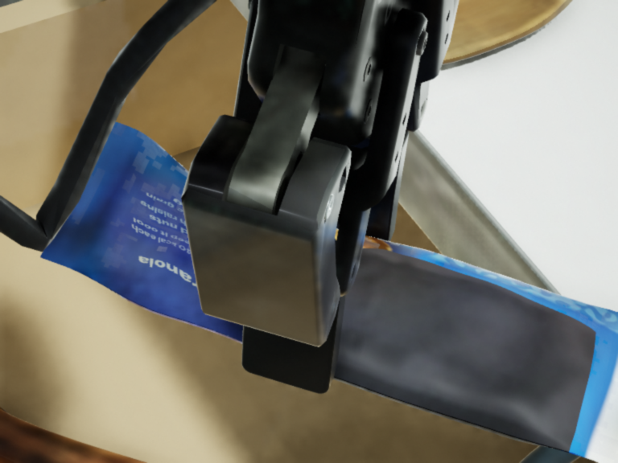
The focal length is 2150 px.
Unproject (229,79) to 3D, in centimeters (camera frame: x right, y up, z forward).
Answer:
(-3.1, 6.0, 84.8)

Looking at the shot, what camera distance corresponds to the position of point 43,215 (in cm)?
36.7

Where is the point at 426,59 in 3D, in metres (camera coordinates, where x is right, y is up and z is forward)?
(0.026, 0.038, 0.475)

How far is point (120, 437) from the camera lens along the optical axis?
766 mm

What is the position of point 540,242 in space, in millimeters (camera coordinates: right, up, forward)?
(62, -3, 579)

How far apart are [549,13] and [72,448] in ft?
0.758

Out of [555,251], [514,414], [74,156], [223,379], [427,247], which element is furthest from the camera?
[427,247]

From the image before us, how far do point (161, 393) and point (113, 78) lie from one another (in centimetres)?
43.6

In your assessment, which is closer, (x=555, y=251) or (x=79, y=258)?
(x=79, y=258)

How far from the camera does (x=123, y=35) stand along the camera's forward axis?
2.602 feet

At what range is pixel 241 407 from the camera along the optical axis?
0.782m

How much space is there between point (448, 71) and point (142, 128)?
24.3 cm

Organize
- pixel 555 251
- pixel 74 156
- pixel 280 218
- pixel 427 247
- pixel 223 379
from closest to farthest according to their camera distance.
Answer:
pixel 74 156 → pixel 280 218 → pixel 555 251 → pixel 223 379 → pixel 427 247

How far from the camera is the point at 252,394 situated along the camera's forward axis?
0.787 metres

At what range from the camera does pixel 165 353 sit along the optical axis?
794 millimetres

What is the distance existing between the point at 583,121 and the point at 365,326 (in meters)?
0.138

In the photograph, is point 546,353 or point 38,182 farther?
point 38,182

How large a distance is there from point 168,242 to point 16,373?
0.278 m

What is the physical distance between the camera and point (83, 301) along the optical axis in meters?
0.806

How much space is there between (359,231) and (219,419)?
331 mm

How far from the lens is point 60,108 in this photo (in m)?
0.802

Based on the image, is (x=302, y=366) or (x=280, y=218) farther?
(x=302, y=366)

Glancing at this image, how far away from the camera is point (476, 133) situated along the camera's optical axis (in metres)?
0.604
